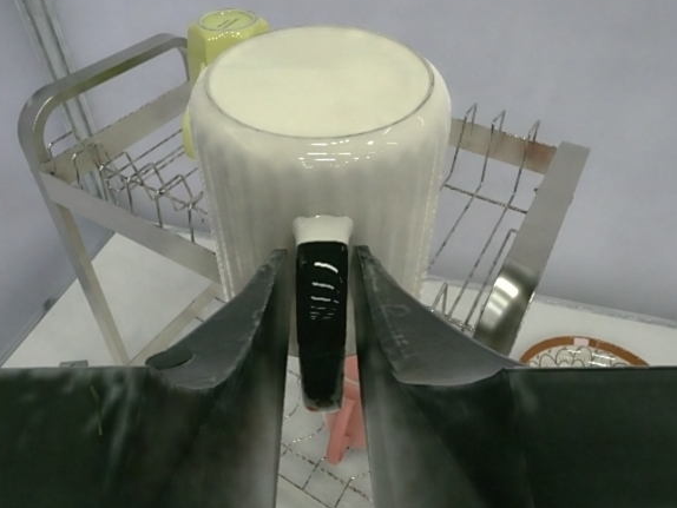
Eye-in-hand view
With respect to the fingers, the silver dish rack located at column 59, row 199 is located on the left.
